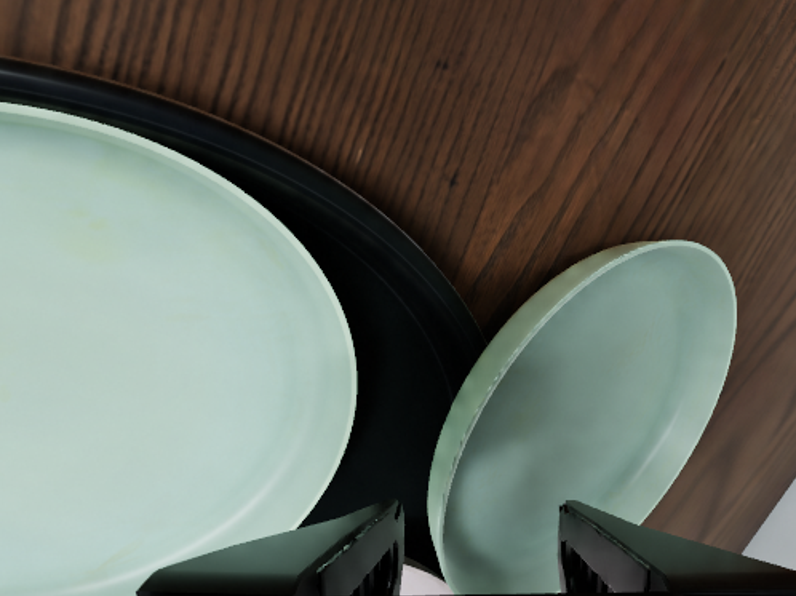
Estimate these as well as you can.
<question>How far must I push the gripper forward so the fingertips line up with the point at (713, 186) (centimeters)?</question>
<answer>14 cm</answer>
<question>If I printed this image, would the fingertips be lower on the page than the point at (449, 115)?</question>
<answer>yes</answer>
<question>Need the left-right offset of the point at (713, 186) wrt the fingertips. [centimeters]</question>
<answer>11 cm to the right</answer>
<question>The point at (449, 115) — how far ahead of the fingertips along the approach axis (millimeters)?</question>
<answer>76 mm</answer>
